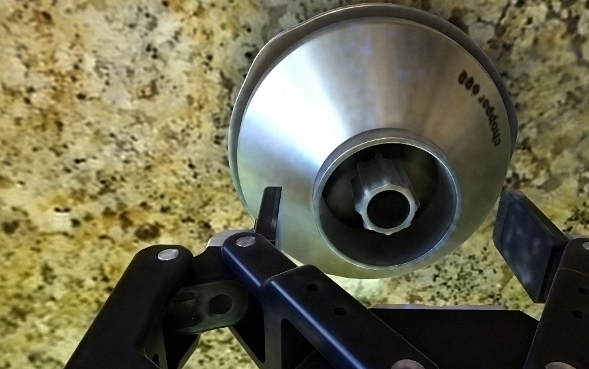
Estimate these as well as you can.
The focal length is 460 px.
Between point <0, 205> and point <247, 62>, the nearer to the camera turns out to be point <247, 62>.
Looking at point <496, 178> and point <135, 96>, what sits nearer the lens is point <496, 178>.
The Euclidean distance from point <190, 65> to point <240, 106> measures 0.04 m.
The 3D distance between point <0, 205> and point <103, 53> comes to 0.11 m.
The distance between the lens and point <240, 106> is 0.22 m.
